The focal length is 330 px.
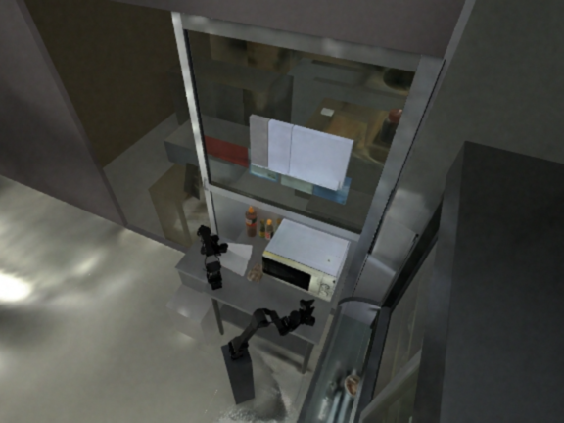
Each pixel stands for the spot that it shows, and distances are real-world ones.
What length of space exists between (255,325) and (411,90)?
1266 millimetres

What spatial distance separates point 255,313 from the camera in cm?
160.8

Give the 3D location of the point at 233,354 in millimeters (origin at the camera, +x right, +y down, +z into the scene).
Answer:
(-258, 765, 1732)

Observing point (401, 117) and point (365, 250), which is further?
point (365, 250)

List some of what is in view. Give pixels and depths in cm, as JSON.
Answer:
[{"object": "microwave oven", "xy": [313, 253], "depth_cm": 198.8}, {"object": "white plate", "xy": [228, 258], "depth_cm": 214.9}]

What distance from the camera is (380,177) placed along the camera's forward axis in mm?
1680

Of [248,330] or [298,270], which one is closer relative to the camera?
[248,330]

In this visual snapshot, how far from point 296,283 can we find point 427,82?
1.30 meters

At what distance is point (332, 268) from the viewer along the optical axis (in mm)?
1915

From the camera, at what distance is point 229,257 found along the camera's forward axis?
215.7 cm

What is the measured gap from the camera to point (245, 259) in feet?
7.24

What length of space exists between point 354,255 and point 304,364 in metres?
0.87

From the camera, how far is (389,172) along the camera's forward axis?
64.57 inches

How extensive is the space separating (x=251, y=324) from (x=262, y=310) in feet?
0.33

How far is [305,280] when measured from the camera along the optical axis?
77.90 inches

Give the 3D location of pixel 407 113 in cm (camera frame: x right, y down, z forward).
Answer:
(53.3, -41.7, 140.6)

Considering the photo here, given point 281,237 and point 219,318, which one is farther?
point 219,318

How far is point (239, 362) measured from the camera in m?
1.79
